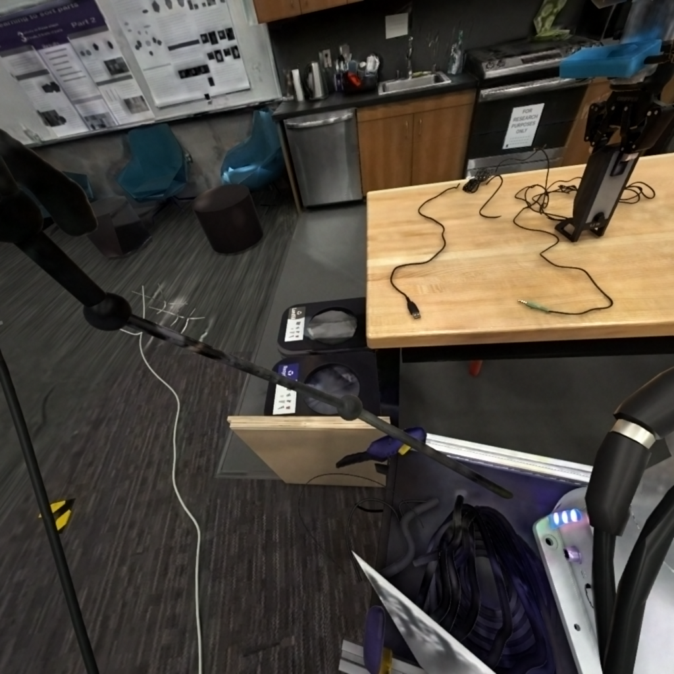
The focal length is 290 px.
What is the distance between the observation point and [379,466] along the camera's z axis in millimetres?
551

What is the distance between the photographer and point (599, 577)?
7.9cm

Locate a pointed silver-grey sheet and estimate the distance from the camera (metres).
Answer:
(416, 628), 0.319 metres

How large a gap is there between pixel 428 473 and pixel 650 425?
1.426 ft

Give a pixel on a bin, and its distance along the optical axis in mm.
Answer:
(329, 326), 1165 mm

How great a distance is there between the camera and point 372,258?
684 mm

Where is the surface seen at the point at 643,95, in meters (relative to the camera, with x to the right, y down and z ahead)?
(0.470, -0.371, 0.445)

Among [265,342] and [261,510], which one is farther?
[265,342]

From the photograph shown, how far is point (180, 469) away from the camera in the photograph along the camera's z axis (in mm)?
1425

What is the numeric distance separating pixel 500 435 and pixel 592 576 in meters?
1.443

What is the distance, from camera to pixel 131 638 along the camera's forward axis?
3.415 feet

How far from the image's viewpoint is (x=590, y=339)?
528 mm

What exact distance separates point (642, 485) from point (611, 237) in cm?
55.6

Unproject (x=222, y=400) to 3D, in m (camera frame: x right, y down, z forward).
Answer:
(-0.655, 0.362, 1.654)

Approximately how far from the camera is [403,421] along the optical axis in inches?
55.69

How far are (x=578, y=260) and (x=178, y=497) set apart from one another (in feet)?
5.517

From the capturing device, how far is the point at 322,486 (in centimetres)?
127.8

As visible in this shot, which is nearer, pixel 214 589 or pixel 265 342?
pixel 214 589

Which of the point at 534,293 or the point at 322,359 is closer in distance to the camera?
the point at 534,293
